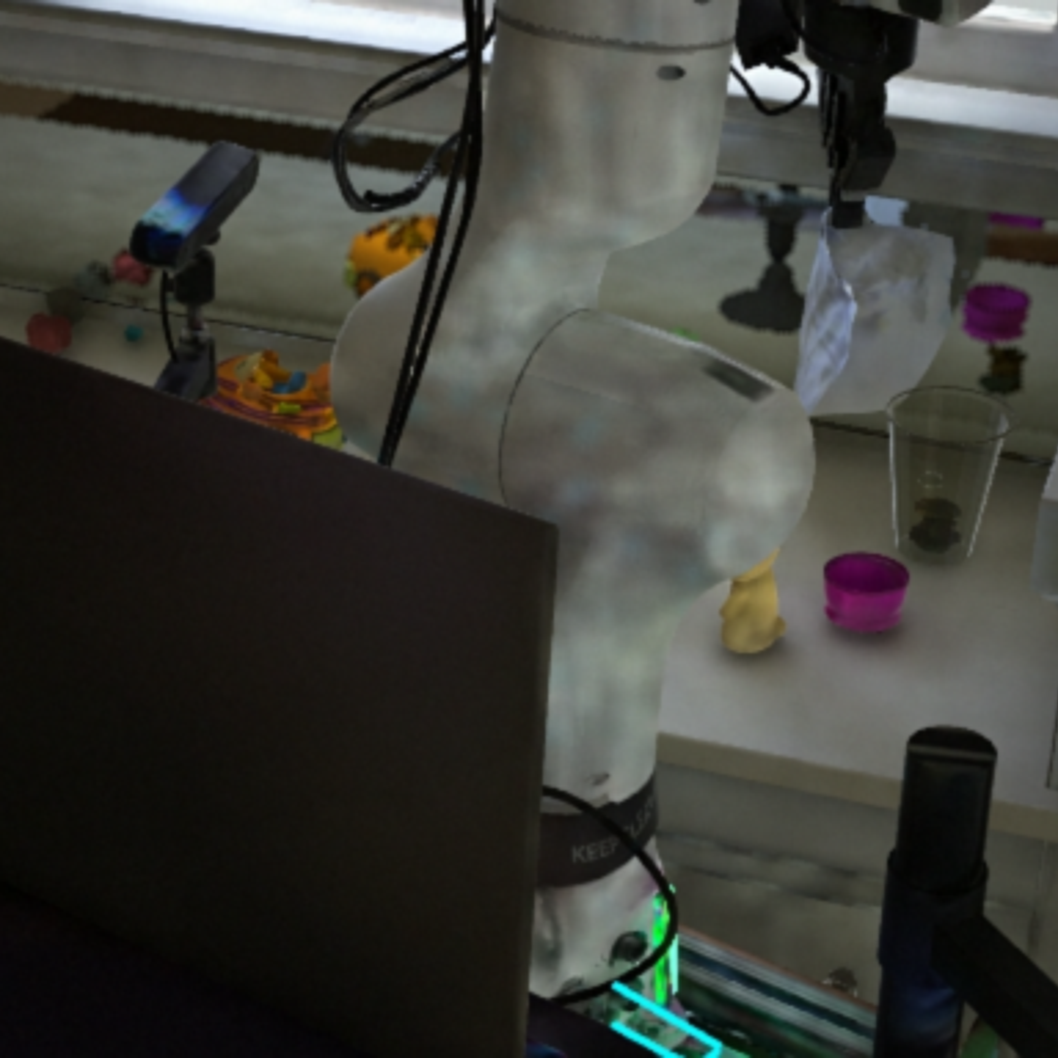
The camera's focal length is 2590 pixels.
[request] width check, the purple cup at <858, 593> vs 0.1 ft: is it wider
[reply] Yes
